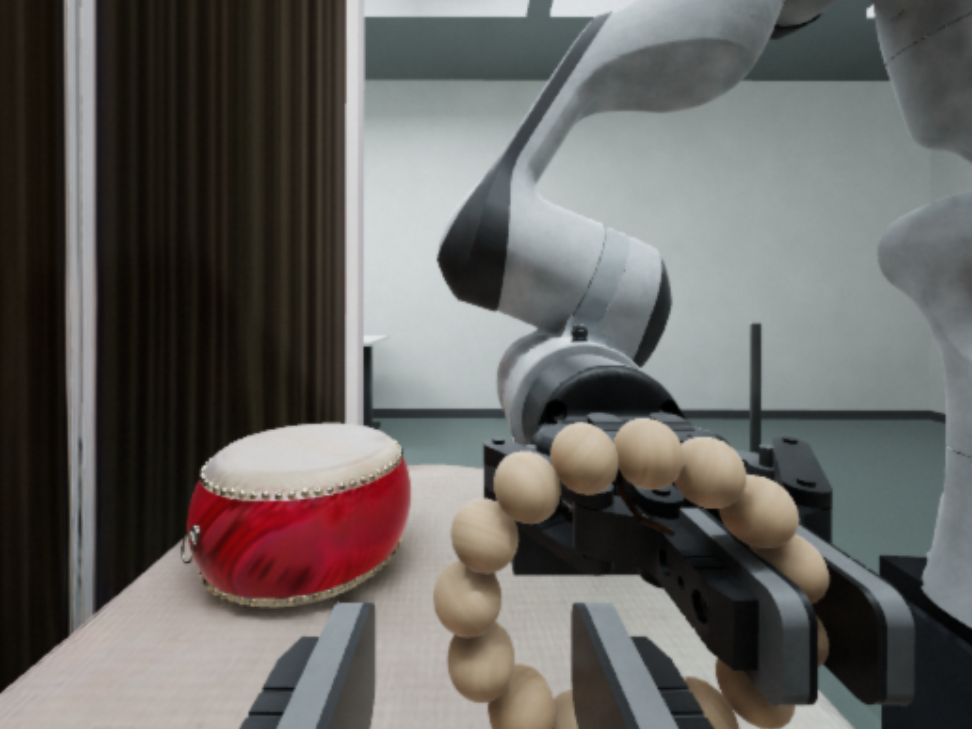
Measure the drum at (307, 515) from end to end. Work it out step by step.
Real span ≈ 21.5 cm
Edge pixels: (188, 515), (408, 515)
Span in pixels = 408 − 188 = 220 px
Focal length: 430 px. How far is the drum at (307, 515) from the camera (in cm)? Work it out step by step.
Distance from the camera = focal length × real span ÷ span in pixels = 430 × 21.5 ÷ 220 = 42.0 cm
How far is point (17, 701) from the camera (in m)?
0.32
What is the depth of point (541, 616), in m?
0.41
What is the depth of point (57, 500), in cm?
64.1
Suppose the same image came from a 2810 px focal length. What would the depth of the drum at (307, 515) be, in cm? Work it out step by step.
Distance from the camera = focal length × real span ÷ span in pixels = 2810 × 21.5 ÷ 220 = 274.6 cm
